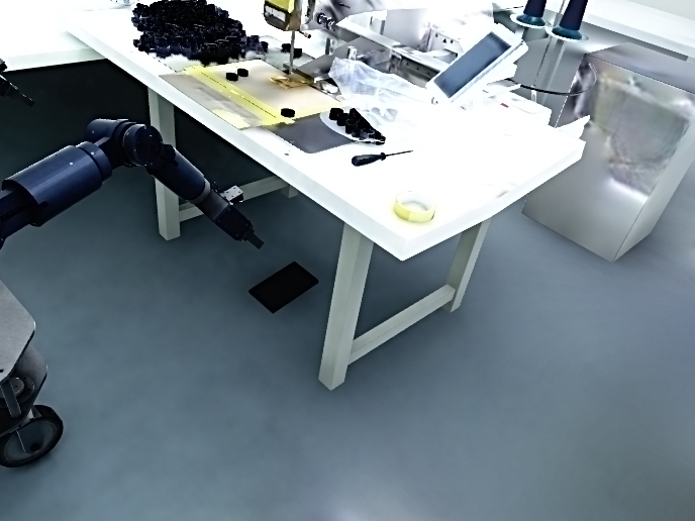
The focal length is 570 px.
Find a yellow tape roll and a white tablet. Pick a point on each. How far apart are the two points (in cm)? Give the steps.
Yellow tape roll: at (407, 195), depth ≈ 118.9 cm
White tablet: at (480, 72), depth ≈ 129.6 cm
Gap across the image ≈ 35.0 cm
Depth gap = 129.6 − 118.9 = 10.7 cm
Straight-line distance = √(gap across the image² + depth gap²) = √(35.0² + 10.7²) = 36.6 cm
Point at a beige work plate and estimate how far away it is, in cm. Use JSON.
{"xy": [267, 103], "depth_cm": 149.3}
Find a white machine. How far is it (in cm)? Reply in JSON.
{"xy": [405, 26], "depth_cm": 191.1}
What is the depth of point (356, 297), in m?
1.542
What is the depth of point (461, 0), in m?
1.905
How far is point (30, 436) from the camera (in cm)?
135.2
